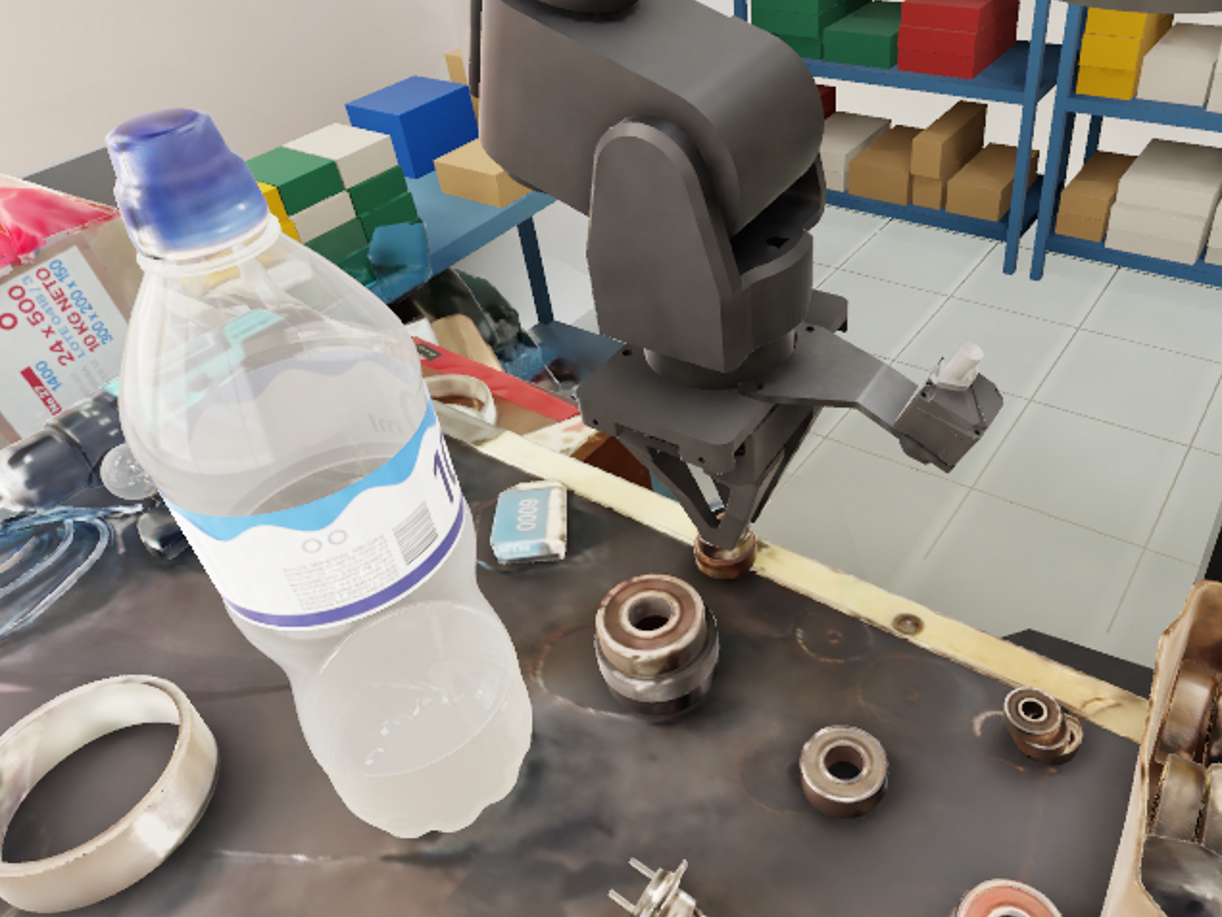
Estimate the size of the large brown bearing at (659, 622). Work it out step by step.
Actual span ≈ 4.6 cm
Edge pixels: (597, 635), (704, 614)
Apparent span = √((704 - 597)² + (635 - 614)²) = 109 px
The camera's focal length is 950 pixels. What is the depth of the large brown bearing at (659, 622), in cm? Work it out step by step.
Distance from the camera = focal length · actual span / apparent span = 950 · 4.6 / 109 = 40.1 cm
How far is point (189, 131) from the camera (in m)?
0.228
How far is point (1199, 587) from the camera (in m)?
0.345
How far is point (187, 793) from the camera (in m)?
0.381
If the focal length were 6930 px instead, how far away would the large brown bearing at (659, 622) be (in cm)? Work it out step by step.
Distance from the camera = focal length · actual span / apparent span = 6930 · 4.6 / 109 = 292.5 cm
